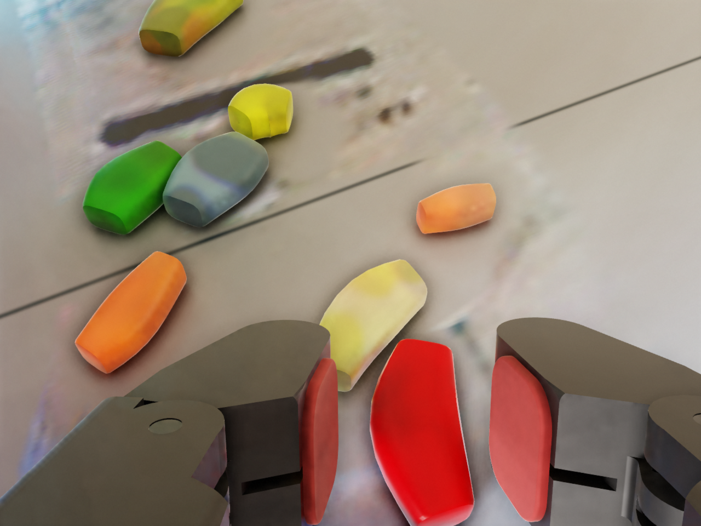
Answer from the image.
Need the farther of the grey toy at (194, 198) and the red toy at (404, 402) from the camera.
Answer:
The grey toy.
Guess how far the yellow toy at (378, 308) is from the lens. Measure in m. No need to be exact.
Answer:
0.22 m.
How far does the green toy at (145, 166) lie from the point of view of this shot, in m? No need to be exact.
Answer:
0.26 m.
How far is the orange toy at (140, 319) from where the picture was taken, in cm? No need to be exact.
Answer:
21 cm.
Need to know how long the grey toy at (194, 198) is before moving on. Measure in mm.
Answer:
45 mm.
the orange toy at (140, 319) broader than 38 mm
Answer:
Nope.
